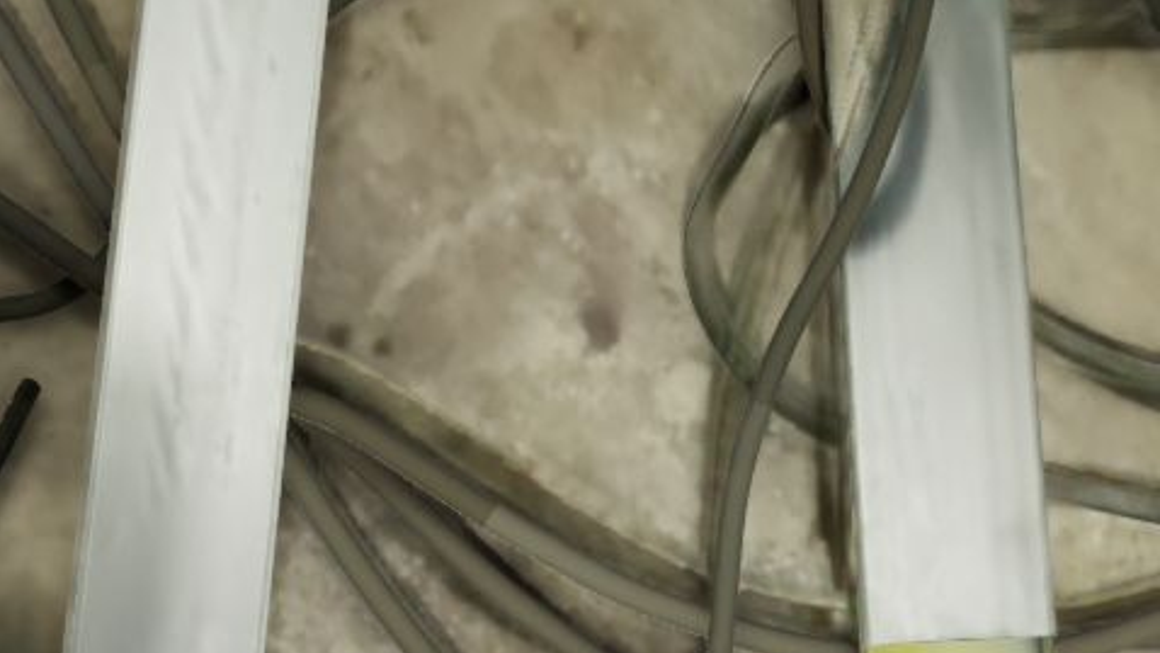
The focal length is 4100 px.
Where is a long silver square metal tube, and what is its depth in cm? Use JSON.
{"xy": [243, 202], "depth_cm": 107.2}
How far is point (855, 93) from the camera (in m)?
1.135
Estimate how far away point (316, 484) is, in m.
1.132
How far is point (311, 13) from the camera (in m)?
1.090
